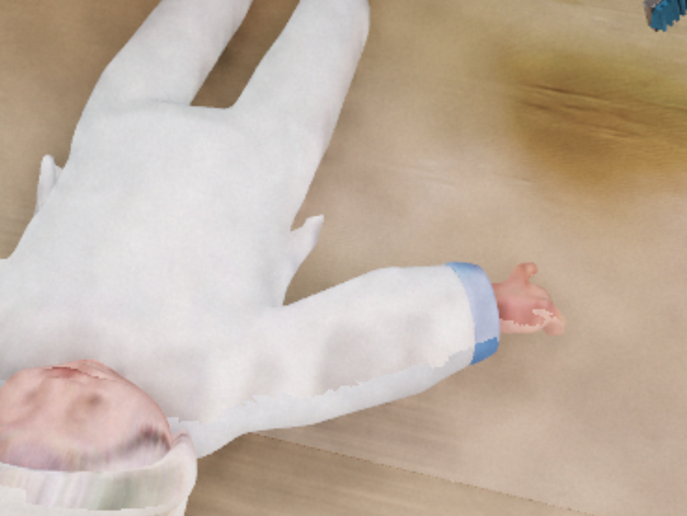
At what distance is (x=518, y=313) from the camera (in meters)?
0.88

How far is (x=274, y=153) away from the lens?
0.90m

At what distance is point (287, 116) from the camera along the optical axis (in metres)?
0.92

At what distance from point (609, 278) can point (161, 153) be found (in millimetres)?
277

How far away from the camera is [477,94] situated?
3.429ft

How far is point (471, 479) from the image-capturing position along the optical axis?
0.89m

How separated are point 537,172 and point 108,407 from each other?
35.0 centimetres

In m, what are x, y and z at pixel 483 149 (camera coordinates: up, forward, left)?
(0.068, 1.019, -0.087)

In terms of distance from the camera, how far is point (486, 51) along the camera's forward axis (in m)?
1.07

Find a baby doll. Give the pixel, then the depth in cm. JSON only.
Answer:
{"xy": [129, 310], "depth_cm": 82.7}

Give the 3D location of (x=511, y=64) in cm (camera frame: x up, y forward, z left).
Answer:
(12.7, 106.0, -10.9)

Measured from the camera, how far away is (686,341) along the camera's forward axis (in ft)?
3.07

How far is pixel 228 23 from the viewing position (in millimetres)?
1016
